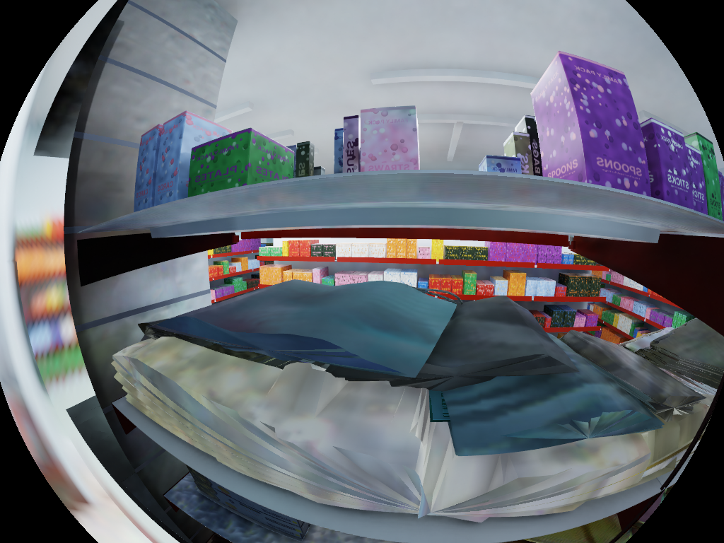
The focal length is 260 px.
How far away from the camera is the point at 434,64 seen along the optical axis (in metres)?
1.13

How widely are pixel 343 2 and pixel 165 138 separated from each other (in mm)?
979

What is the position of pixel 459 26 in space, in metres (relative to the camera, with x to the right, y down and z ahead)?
(0.457, -1.144, 0.771)

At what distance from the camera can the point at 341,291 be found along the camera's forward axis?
42.3 centimetres

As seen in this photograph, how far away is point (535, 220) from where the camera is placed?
25.7 cm

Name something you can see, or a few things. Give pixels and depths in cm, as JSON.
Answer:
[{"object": "teal bag", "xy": [351, 312], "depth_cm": 31.8}]

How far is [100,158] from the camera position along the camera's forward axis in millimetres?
375

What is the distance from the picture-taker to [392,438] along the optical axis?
21.9 centimetres

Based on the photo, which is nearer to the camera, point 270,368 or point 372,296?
point 270,368

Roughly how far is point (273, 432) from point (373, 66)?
1.69 meters

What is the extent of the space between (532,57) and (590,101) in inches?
51.31

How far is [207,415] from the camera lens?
26.0 cm

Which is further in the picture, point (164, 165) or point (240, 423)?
point (164, 165)

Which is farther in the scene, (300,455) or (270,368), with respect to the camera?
(270,368)

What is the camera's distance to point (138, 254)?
0.43 metres

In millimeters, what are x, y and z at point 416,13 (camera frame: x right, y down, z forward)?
(239, -1138, 731)

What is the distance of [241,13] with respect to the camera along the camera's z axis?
0.65 m

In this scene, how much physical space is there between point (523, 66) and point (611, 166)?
1418 millimetres
